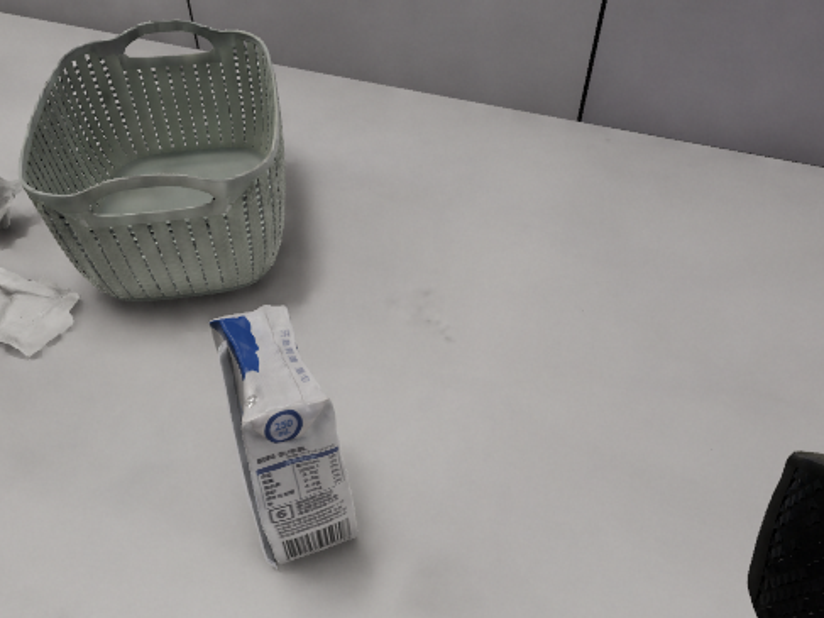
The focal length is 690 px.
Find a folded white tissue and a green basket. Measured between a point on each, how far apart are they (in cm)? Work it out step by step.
Folded white tissue: at (10, 322), depth ≈ 43.8 cm
Green basket: at (205, 231), depth ≈ 41.4 cm
Gap across the image ≈ 14.0 cm
Depth gap = 43.8 − 41.4 = 2.4 cm
Distance = √(gap across the image² + depth gap²) = √(14.0² + 2.4²) = 14.2 cm
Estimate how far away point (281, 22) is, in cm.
66.9
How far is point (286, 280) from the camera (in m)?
0.477
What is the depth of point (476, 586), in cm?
32.8
